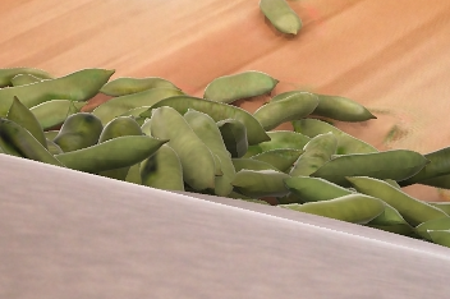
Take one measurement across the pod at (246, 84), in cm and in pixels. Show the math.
Actual size ≈ 3.2 cm
Endpoints: (203, 95), (274, 78)
Size in pixels = √((274 − 203)² + (95 − 78)²) = 73 px
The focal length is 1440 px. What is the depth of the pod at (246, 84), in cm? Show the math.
Depth = focal length × actual size ÷ size in pixels = 1440 × 3.2 ÷ 73 = 63.1 cm
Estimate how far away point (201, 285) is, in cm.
24.5
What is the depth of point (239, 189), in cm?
46.0
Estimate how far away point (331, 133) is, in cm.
55.3
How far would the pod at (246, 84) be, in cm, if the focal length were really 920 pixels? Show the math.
Depth = focal length × actual size ÷ size in pixels = 920 × 3.2 ÷ 73 = 40.3 cm
